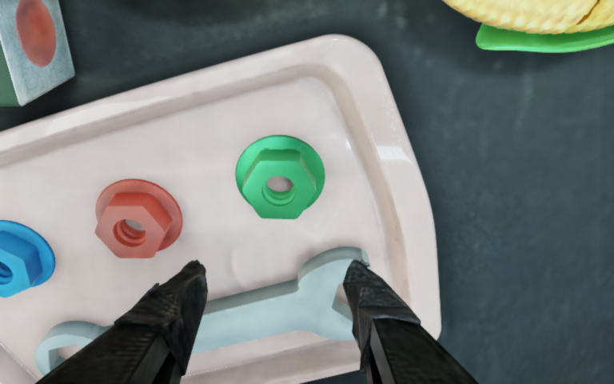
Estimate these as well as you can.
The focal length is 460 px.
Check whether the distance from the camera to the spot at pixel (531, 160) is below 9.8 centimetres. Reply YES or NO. NO.
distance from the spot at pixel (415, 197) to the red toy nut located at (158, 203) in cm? 9.8 centimetres.
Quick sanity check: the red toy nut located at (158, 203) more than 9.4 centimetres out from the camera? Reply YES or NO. YES.
